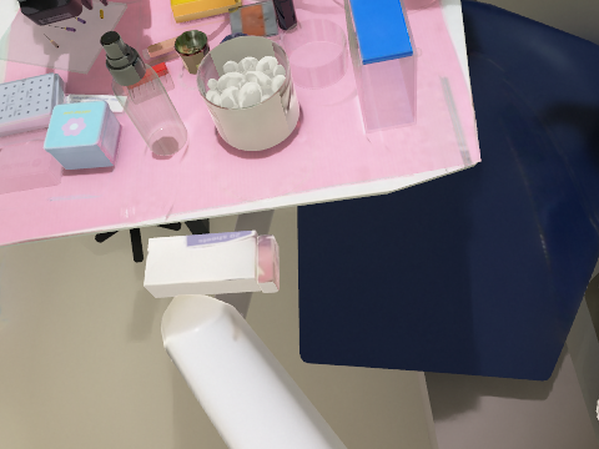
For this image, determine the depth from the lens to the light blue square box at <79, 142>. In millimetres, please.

The distance from the camera to the light blue square box at <79, 142> is 508mm.

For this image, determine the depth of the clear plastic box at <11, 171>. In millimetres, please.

The distance from the camera to the clear plastic box at <11, 171> is 524mm.

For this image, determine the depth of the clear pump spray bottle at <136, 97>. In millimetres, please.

The distance from the camera to the clear pump spray bottle at <136, 97> is 464mm.

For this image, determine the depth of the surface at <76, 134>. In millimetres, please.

The distance from the camera to the surface at <76, 134> is 513mm.

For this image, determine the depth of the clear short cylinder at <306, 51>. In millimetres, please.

The distance from the camera to the clear short cylinder at <306, 51> is 562mm.

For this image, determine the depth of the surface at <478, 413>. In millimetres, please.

The distance from the camera to the surface at <478, 413> is 1019mm.

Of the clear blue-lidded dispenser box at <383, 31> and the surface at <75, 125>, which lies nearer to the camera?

Looking at the clear blue-lidded dispenser box at <383, 31> and the surface at <75, 125>, the camera sits closer to the clear blue-lidded dispenser box at <383, 31>.

